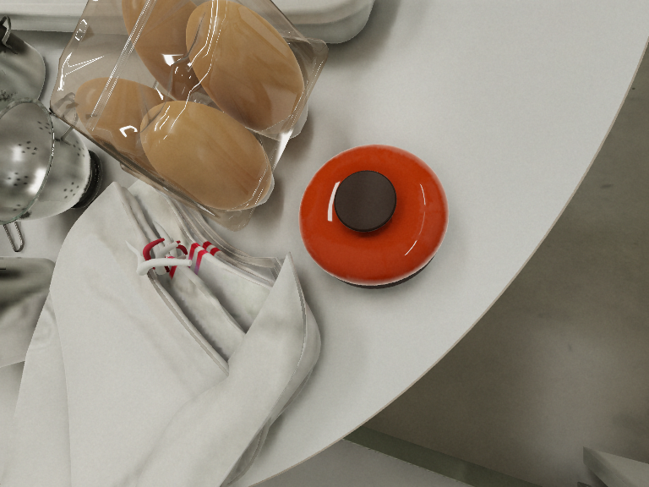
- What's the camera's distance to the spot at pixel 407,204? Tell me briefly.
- Looking through the camera, the spot at pixel 407,204 is about 76 mm away.
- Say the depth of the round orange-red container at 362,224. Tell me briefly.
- The round orange-red container at 362,224 is at a depth of 74 mm.
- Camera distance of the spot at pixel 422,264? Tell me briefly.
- The estimated depth of the spot at pixel 422,264 from the camera is 81 mm.
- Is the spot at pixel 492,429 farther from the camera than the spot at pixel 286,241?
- Yes.
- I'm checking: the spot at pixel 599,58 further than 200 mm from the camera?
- No.
